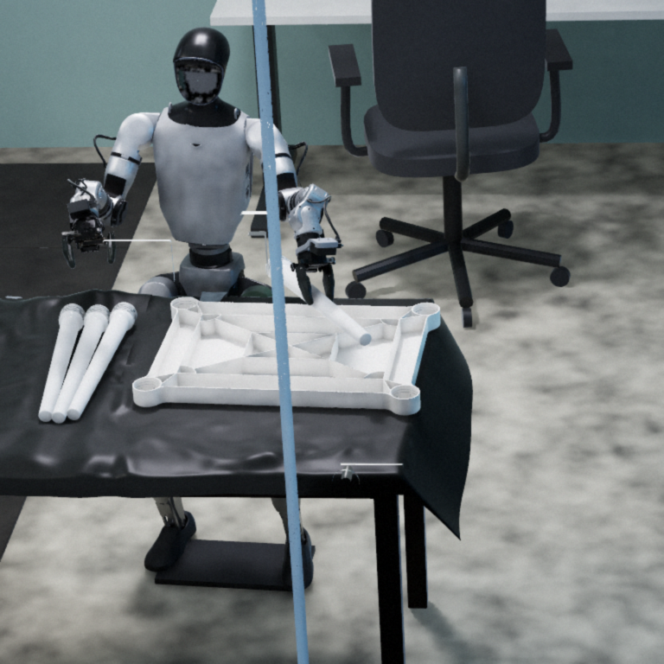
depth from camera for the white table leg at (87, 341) 15.3 ft
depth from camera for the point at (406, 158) 20.3 ft
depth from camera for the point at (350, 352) 15.2 ft
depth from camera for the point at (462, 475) 14.5 ft
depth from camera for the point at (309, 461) 13.9 ft
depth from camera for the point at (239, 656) 16.4 ft
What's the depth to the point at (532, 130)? 20.7 ft
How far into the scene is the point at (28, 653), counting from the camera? 16.5 ft
